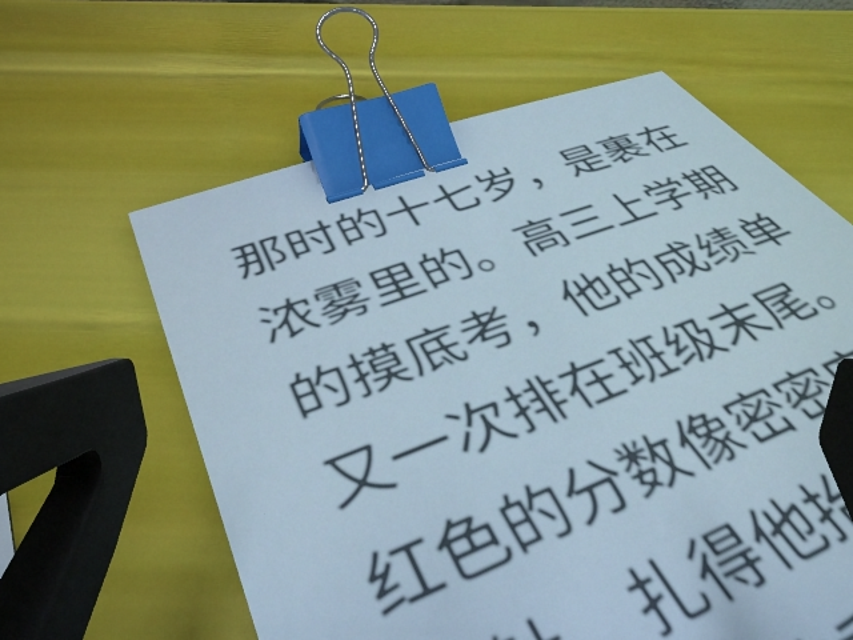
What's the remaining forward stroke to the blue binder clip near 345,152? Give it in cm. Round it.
15
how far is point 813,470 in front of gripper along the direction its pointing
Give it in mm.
51
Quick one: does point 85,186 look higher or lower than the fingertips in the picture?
higher
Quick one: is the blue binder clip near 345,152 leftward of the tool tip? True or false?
true
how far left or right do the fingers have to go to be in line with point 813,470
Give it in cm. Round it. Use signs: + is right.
8
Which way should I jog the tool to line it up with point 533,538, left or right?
right
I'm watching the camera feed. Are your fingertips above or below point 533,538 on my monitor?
above
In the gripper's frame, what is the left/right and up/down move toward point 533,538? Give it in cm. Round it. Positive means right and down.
2, 6
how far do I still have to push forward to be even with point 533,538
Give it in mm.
35
